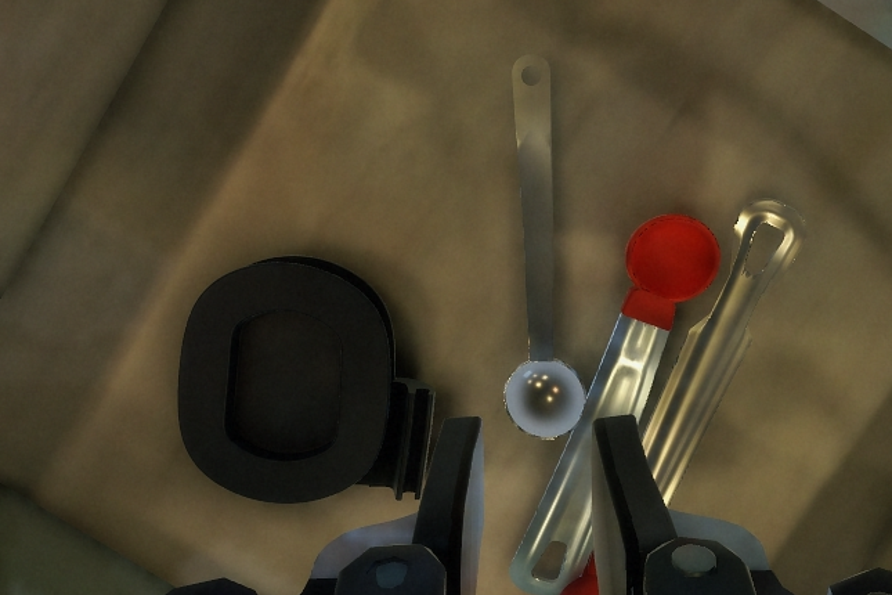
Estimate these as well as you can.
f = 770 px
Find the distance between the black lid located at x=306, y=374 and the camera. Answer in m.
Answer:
Close to 0.201 m.
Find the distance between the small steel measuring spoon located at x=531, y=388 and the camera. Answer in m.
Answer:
Close to 0.211 m.
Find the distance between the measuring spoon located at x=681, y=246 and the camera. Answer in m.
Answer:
Close to 0.205 m.
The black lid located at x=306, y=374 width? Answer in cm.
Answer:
It measures about 5.9 cm.
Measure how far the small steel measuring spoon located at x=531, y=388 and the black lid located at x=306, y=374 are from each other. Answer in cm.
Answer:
Around 6.0 cm.
